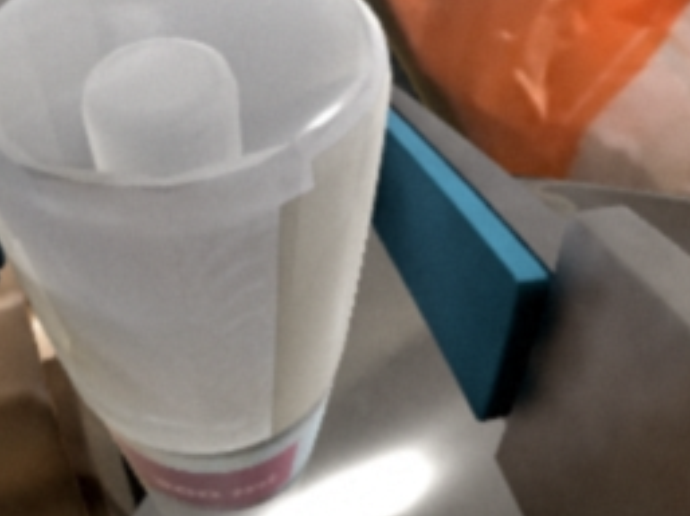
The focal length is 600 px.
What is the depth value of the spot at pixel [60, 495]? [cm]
11.0

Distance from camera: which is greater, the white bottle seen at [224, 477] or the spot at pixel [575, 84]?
spot at pixel [575, 84]

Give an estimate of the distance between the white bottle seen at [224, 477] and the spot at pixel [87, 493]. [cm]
4.2

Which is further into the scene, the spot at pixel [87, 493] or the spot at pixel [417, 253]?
spot at pixel [87, 493]

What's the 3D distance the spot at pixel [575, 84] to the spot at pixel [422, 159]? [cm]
23.7

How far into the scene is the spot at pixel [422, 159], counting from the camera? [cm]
6.3

